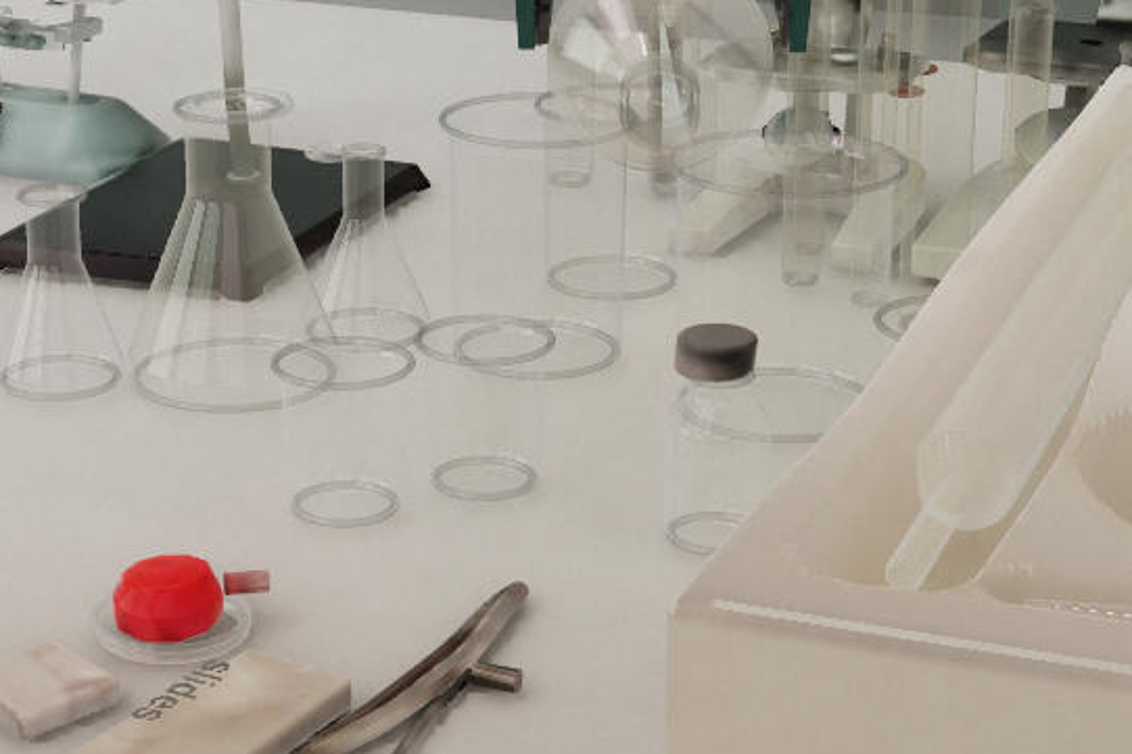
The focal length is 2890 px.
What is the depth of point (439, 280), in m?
1.22
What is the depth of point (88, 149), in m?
1.37
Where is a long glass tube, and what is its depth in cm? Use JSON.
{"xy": [984, 485], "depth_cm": 62.3}
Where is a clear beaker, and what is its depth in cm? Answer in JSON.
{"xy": [487, 416], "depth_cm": 97.5}
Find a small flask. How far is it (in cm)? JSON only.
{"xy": [59, 347], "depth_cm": 108.3}
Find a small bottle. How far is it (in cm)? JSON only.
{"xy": [723, 441], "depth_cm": 92.5}
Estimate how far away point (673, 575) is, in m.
0.93
